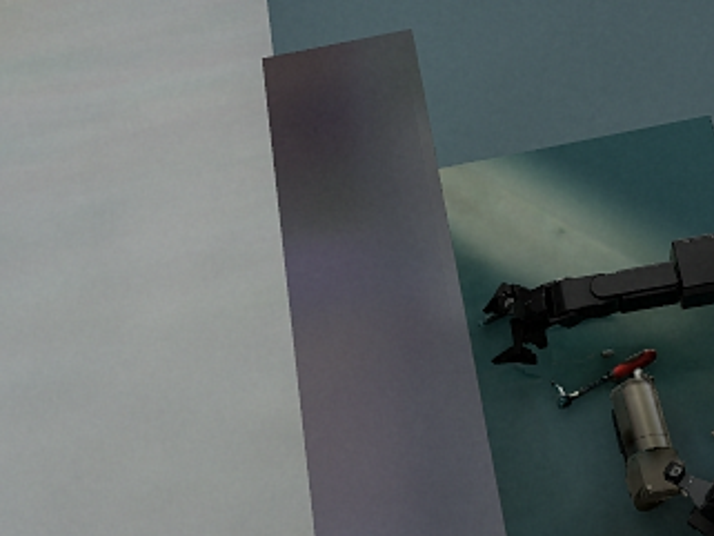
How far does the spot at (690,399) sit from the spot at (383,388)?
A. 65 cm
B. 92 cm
A
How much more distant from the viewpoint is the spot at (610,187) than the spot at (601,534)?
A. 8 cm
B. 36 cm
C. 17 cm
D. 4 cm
B
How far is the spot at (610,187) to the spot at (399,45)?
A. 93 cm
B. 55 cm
B
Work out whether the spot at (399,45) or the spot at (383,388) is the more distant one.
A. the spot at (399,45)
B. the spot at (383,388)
A
